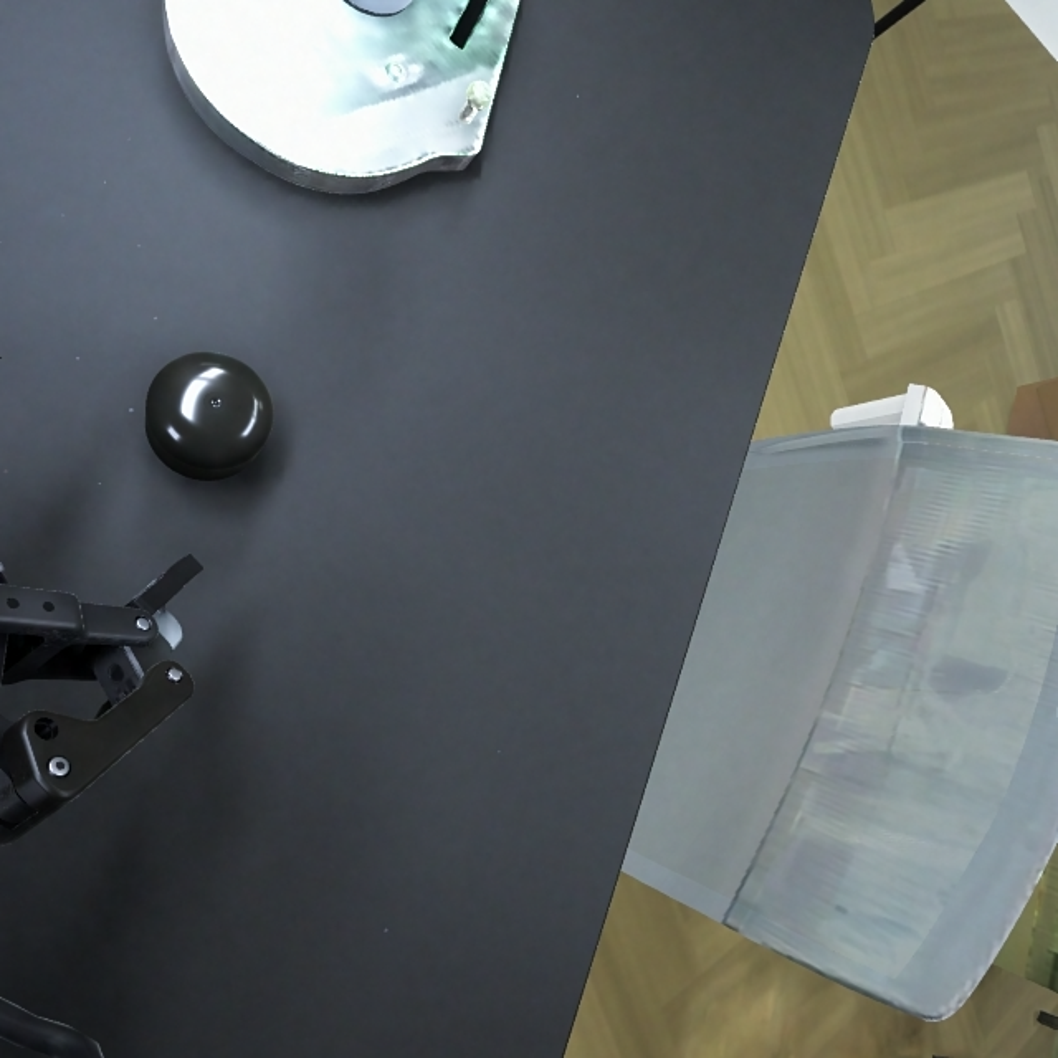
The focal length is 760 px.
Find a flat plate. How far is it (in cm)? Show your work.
Position in the image: (324, 114)
Opposite edges: (187, 96), (494, 96)
Span in the image = 494 − 187 = 307 px
Actual span ≈ 14.8 cm
Depth = focal length × actual span / span in the image = 760 × 14.8 / 307 = 36.6 cm
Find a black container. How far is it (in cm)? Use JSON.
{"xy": [225, 397], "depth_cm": 31.5}
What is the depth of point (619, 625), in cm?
45.6
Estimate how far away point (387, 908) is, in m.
0.38
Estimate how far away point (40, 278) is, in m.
0.33
